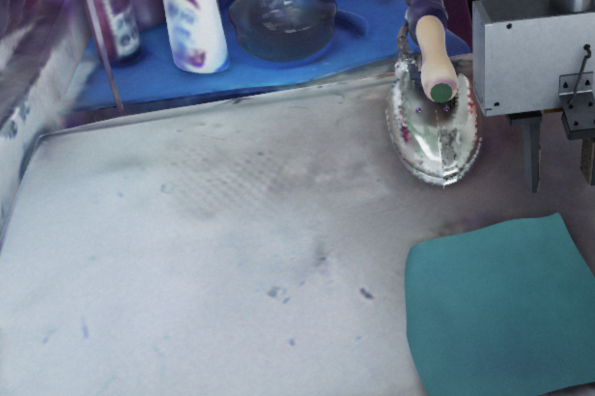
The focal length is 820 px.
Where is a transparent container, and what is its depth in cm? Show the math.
Pixel: (273, 35)
Edge pixels: (232, 4), (333, 20)
Apparent size = √((333 − 232)² + (20 − 4)²) = 102 px
Real size ≈ 15.0 cm
Depth = focal length × real size / apparent size = 820 × 15.0 / 102 = 120.6 cm
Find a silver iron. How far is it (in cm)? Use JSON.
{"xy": [425, 124], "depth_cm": 91.3}
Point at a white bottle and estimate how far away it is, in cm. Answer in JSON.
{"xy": [193, 55], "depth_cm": 115.1}
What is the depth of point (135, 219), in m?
0.851
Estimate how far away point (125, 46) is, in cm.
118.8
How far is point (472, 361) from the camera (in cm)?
66.7
